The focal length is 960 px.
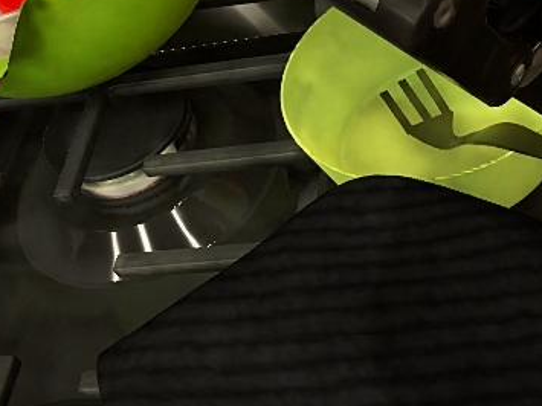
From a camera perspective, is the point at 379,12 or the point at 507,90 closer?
the point at 379,12

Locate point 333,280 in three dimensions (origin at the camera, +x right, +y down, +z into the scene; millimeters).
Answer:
(18, 23, 280)

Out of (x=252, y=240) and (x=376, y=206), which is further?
(x=252, y=240)

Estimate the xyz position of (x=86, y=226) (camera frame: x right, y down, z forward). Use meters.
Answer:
(-0.095, 0.012, 0.505)

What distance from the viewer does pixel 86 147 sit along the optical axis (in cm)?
46.5

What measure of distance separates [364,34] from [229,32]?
7.42 inches

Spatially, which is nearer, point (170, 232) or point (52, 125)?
point (170, 232)

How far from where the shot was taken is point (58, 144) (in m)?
0.517

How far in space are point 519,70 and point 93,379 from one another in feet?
0.787

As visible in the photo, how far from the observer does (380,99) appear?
1.395 ft

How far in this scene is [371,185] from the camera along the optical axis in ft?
1.000

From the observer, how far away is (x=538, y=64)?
212 mm

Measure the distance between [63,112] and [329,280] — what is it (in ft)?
0.961

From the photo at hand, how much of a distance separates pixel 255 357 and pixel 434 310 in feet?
0.167

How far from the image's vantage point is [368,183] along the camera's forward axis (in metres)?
0.306

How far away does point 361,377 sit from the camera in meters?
0.249

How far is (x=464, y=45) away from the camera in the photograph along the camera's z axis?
161 millimetres
